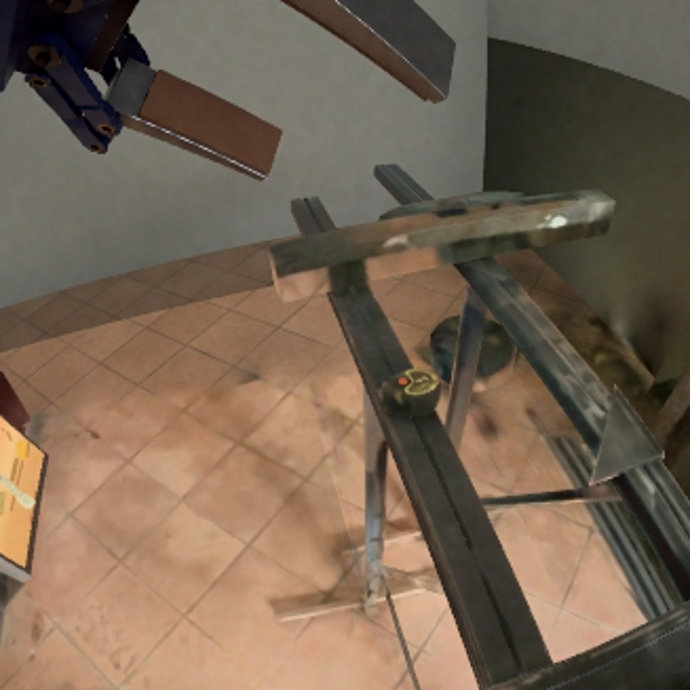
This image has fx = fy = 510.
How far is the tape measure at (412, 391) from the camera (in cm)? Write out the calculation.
True size ≈ 7.2 cm
Endpoints: (382, 391), (441, 391)
Apparent size = 441 - 382 = 59 px
Distance = focal length · true size / apparent size = 510 · 7.2 / 59 = 62.2 cm
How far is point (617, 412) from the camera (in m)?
0.580
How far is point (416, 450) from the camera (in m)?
0.586
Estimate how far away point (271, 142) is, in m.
0.175
